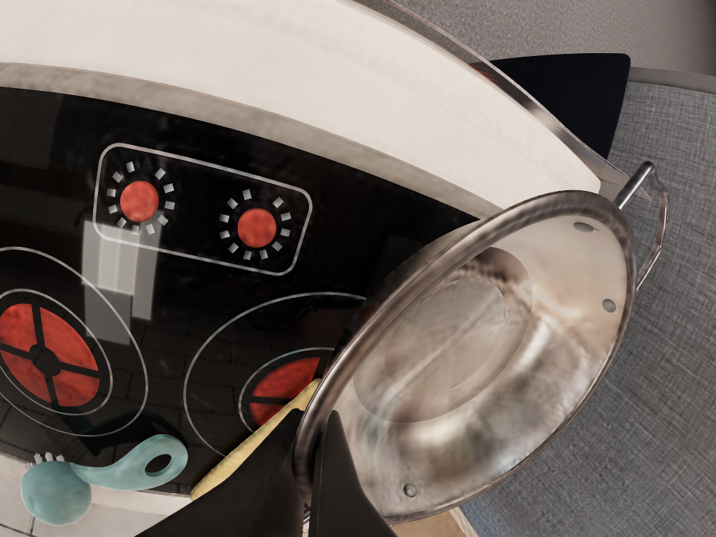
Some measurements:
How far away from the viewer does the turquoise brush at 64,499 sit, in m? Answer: 0.079m.
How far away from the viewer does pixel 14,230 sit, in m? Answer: 0.065m.
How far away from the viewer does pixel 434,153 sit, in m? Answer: 0.112m.
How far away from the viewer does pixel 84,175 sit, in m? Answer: 0.071m.
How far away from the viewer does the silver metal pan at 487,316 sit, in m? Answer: 0.090m.
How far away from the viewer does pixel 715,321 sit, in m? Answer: 0.122m.
